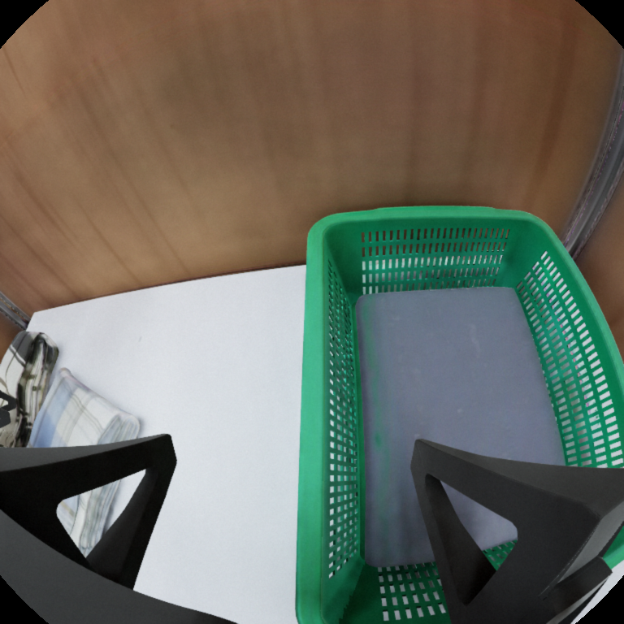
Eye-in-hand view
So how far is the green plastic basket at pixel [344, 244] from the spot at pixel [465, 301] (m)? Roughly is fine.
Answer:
Approx. 0.14 m.
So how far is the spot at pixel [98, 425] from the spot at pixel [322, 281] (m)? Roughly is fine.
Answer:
Approx. 0.30 m.
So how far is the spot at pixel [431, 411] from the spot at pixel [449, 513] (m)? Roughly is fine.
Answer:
Approx. 0.15 m.
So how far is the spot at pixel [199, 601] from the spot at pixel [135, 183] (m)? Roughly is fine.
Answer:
Approx. 0.46 m.
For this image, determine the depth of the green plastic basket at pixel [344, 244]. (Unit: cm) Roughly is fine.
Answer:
Approx. 27 cm.
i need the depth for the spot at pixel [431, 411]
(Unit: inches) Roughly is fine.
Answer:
Approx. 8 in.
